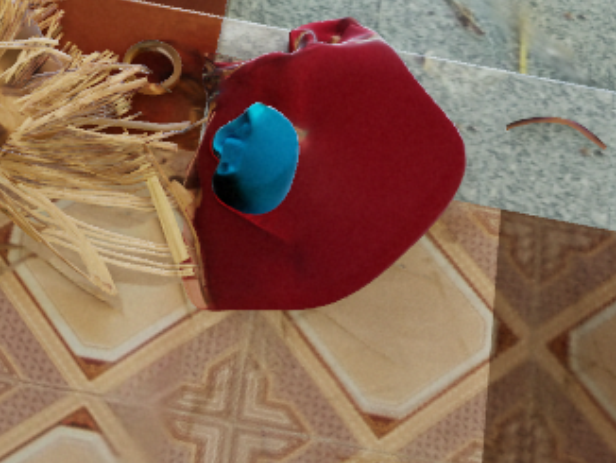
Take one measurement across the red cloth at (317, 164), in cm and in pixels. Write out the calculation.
Real size ≈ 40.3 cm
Endpoints: (188, 164), (466, 164)
Size in pixels = 466 - 188 = 278 px
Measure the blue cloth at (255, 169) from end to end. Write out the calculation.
Real size ≈ 16.0 cm
Endpoints: (255, 104), (255, 214)
Size in pixels = 214 - 104 = 110 px
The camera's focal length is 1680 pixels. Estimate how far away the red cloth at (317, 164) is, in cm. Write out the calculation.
Distance = focal length · real size / size in pixels = 1680 · 40.3 / 278 = 243.5 cm
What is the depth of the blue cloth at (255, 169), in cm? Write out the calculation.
Distance = focal length · real size / size in pixels = 1680 · 16.0 / 110 = 244.4 cm
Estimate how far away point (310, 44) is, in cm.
249.5
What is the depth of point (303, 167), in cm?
242.9
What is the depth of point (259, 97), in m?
2.461
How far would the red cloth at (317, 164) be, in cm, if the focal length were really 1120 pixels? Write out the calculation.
Distance = focal length · real size / size in pixels = 1120 · 40.3 / 278 = 162.4 cm
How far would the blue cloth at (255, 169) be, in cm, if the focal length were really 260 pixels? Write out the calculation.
Distance = focal length · real size / size in pixels = 260 · 16.0 / 110 = 37.8 cm
